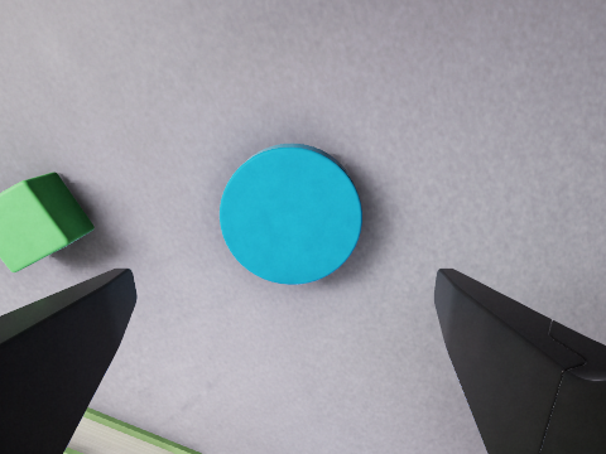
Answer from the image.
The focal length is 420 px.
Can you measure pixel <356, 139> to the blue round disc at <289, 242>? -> The distance is about 48 mm.
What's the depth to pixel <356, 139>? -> Roughly 162 mm from the viewpoint.
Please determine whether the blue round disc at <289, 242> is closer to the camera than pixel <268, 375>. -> yes
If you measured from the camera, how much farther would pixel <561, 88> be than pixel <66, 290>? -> Approximately 56 mm.
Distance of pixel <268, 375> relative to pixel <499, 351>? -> Around 135 mm.
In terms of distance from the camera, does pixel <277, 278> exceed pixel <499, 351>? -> yes
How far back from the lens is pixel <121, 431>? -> It's roughly 204 mm from the lens.
